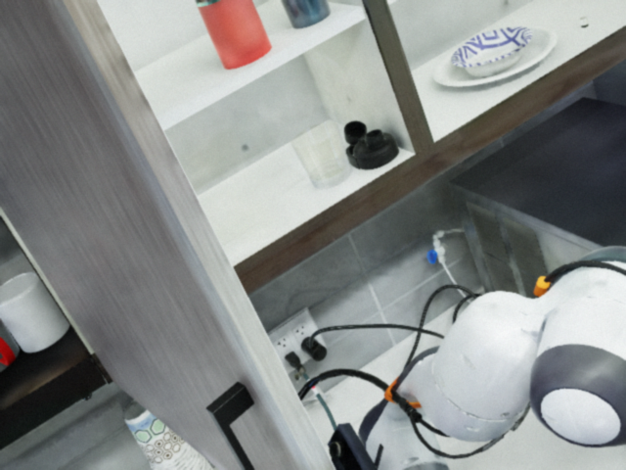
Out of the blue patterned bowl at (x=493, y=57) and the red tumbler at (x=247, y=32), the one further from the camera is the blue patterned bowl.
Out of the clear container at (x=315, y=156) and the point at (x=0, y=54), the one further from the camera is the clear container at (x=315, y=156).
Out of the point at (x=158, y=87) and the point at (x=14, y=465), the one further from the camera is the point at (x=14, y=465).
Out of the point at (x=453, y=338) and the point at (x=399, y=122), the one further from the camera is the point at (x=399, y=122).
